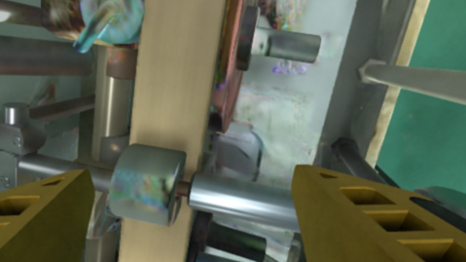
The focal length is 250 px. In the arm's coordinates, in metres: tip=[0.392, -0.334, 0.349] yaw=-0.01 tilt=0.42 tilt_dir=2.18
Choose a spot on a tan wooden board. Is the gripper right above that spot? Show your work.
Tan wooden board: at (166, 93)
Where the gripper would land: (247, 83)
Error right in the picture ~ -0.041 m
Error up in the picture ~ 0.020 m (measured in the arm's xy plane; from this camera angle, the point appears below the landing spot)
Picture right, in the arm's axes = (cos(yaw), sin(yaw)) = (cos(-0.01), sin(-0.01)) = (1.000, -0.010)
Picture up, in the arm's axes = (-sin(yaw), cos(yaw)) = (0.010, 1.000)
Move = error right * picture right + error up * picture up = -0.041 * (1.000, -0.010) + 0.020 * (0.010, 1.000) = (-0.041, 0.020) m
New position = tip + move = (0.392, -0.334) + (-0.041, 0.020) = (0.351, -0.314) m
Distance to move = sqrt((-0.041)**2 + 0.020**2) = 0.046 m
Lined up (within 0.02 m)? 0.046 >= 0.02, so no
